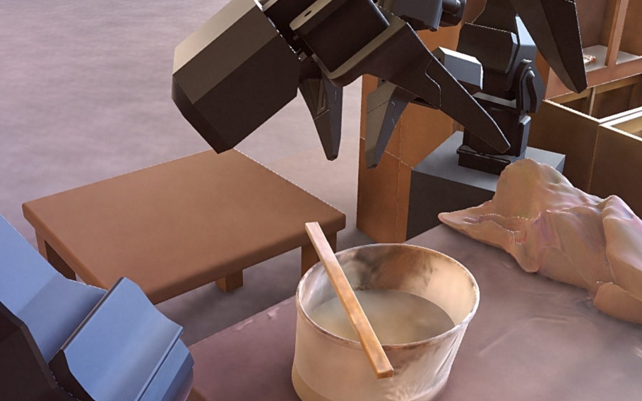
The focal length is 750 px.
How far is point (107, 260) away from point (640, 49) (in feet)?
2.834

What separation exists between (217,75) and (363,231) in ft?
4.157

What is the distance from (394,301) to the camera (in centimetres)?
57.7

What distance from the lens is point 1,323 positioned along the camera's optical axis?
0.322 metres

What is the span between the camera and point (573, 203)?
2.158ft

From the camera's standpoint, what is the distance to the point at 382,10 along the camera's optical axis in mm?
252

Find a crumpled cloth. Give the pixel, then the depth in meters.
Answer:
(578,236), 0.639 meters

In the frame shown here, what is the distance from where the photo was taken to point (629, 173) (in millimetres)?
934

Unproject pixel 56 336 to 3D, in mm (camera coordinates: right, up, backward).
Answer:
(-115, -59, -327)

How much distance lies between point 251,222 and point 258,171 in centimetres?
15.6

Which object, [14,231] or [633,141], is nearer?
[14,231]

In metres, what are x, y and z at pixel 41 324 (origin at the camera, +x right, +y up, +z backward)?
(-0.121, -0.054, -0.326)

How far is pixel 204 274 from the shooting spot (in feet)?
2.964

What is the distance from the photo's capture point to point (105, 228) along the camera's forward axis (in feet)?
3.219

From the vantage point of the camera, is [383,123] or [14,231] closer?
[14,231]

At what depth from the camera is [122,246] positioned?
3.090 feet

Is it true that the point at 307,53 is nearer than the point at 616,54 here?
Yes

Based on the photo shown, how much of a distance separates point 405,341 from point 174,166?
0.695m
